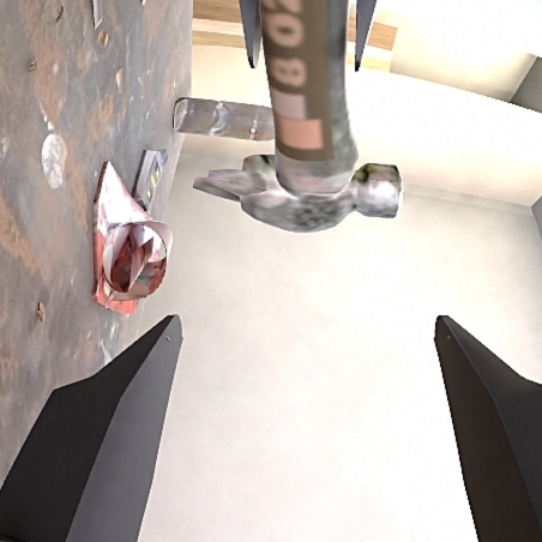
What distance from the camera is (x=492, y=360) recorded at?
68mm

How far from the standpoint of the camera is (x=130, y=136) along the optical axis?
492mm

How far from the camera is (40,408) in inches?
12.19

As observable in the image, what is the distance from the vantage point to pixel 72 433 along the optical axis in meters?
0.056

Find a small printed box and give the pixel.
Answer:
[144,185]

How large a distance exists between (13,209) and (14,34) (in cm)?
10.6

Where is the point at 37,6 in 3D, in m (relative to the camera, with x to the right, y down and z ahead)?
(-0.147, -0.160, 0.220)

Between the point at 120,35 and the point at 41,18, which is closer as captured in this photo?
the point at 41,18

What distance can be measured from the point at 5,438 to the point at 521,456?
0.303 meters

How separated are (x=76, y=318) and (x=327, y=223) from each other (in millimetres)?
293

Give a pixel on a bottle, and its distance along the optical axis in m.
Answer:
[232,116], 0.721 m

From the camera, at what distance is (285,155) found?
0.155 m

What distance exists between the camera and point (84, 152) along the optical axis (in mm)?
360

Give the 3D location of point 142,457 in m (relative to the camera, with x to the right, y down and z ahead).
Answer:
(-0.022, 0.030, 0.068)

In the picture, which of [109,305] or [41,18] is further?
[109,305]

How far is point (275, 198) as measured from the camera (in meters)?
0.176

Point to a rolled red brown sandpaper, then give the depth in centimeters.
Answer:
(119,262), 47.6 centimeters

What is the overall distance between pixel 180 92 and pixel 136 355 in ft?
2.511

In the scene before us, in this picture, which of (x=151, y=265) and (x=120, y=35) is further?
(x=151, y=265)

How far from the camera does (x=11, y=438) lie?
10.18 inches
